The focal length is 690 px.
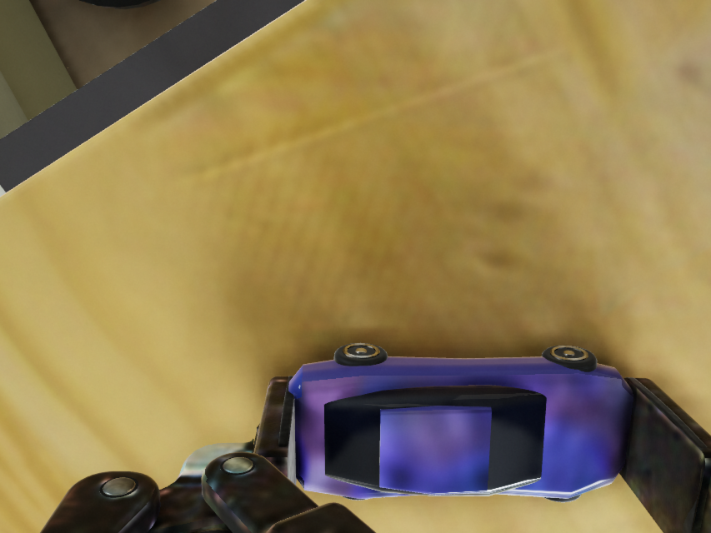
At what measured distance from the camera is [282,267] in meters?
0.16

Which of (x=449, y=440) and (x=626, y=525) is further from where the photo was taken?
(x=626, y=525)

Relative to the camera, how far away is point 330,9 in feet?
0.47

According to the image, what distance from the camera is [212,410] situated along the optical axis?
165mm

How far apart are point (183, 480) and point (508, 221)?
0.284 ft

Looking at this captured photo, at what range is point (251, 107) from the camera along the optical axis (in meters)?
0.15

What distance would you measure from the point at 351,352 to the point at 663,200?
77 mm

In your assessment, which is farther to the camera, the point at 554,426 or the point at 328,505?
the point at 554,426

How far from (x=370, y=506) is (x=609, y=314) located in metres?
0.07

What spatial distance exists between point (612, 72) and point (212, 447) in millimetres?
112

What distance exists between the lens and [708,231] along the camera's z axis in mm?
157

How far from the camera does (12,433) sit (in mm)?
165

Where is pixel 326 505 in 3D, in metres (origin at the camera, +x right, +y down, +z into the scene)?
(-0.004, 0.034, 0.098)

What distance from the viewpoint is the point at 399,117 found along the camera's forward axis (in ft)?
0.49

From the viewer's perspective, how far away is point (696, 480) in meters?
0.13

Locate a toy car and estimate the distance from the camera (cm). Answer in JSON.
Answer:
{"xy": [416, 411], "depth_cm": 14.0}

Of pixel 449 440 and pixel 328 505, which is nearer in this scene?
pixel 328 505

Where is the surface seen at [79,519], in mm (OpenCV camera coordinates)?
(-40, 37, 100)
